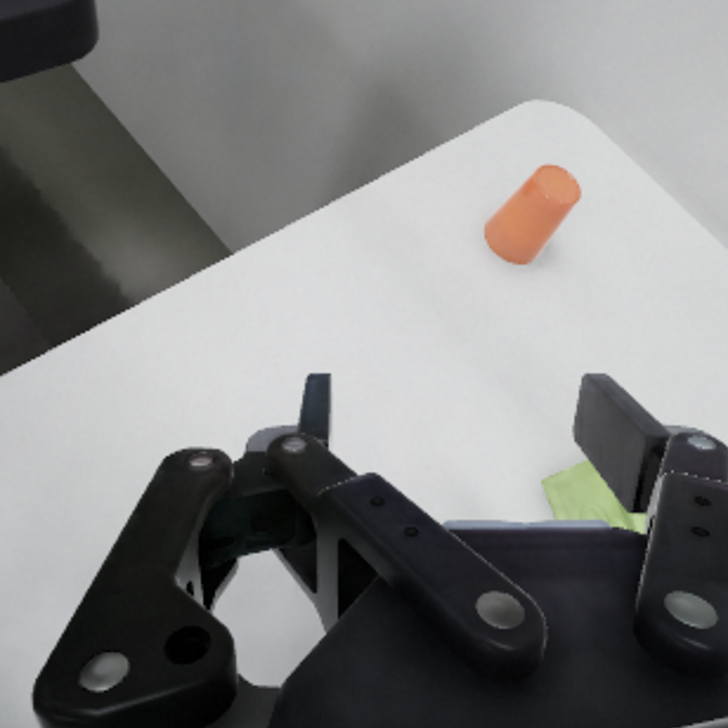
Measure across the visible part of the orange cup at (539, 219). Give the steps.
True span ≈ 3.5 cm
Opposite edges: (511, 194), (555, 233)
Span in the image = √((555 - 511)² + (233 - 194)²) = 59 px
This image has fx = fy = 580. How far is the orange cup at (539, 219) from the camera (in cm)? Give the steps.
Depth = focal length × true span / span in the image = 580 × 3.5 / 59 = 34.4 cm
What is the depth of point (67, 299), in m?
0.98
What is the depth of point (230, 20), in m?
0.74
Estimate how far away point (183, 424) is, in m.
0.27
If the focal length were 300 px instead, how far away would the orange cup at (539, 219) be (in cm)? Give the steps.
Depth = focal length × true span / span in the image = 300 × 3.5 / 59 = 17.8 cm
